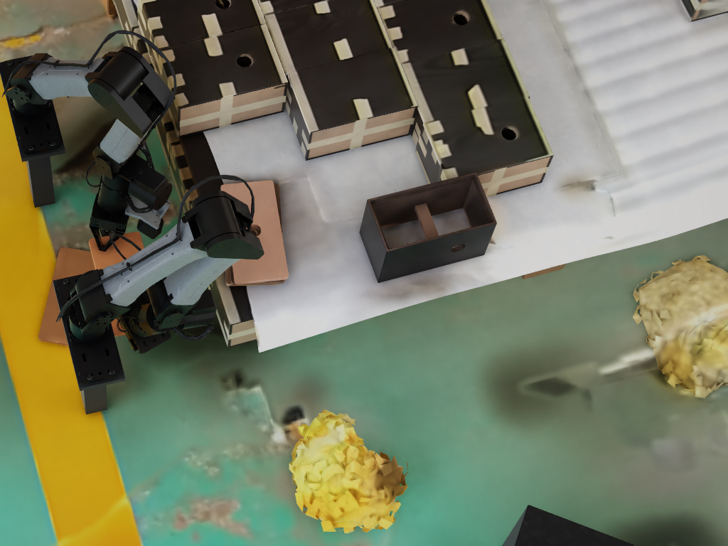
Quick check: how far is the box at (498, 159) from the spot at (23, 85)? 0.88m
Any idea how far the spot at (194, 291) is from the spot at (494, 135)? 0.68m
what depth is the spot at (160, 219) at 3.22m
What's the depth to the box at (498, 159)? 3.21m
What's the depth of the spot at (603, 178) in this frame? 3.35m
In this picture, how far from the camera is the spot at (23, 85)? 3.02m
